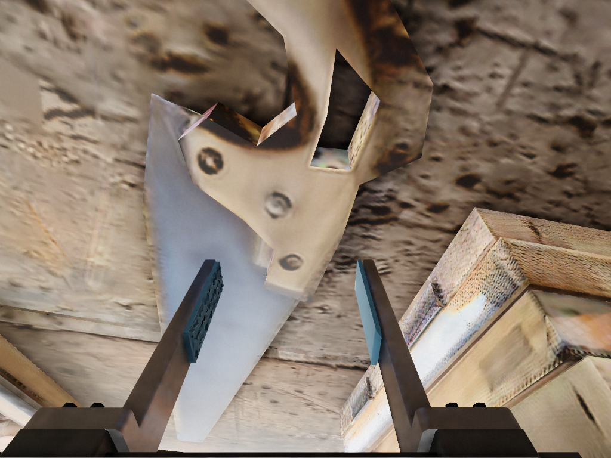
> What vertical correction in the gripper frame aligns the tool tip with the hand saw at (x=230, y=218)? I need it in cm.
The up/down move of the end effector in its own frame that lines it up with the hand saw at (x=230, y=218) is 3.0 cm up.
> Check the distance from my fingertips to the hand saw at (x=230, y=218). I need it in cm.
I estimate 4.5 cm.
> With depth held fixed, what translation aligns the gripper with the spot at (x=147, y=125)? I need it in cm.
The move is 6.5 cm left and 7.9 cm up.
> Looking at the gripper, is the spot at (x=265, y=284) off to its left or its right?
Left for the spot at (x=265, y=284).
